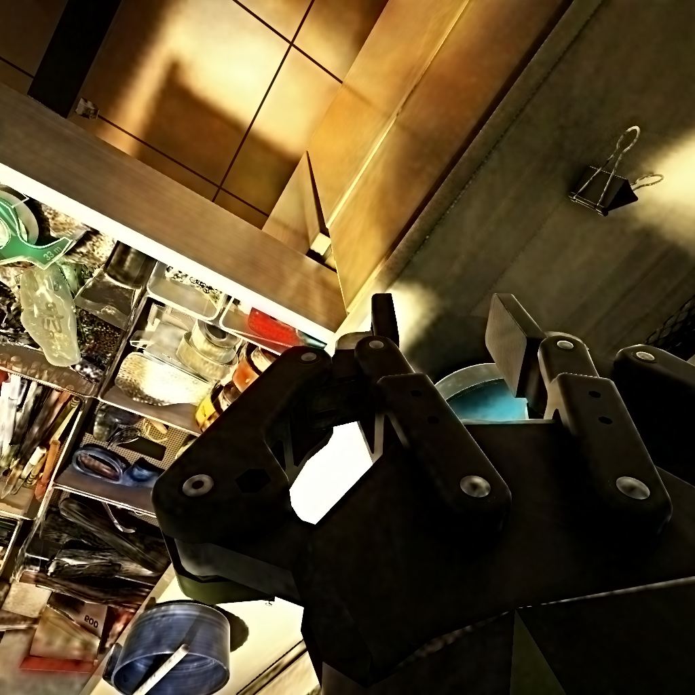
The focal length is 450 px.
The range from the camera to the open drawer at (97, 185) is 339mm.
The range from the camera to the black binder clip at (600, 184) is 244mm.
The range from the camera to the spot at pixel (308, 268) is 471mm.
The range from the camera to the spot at pixel (146, 389) is 513mm.
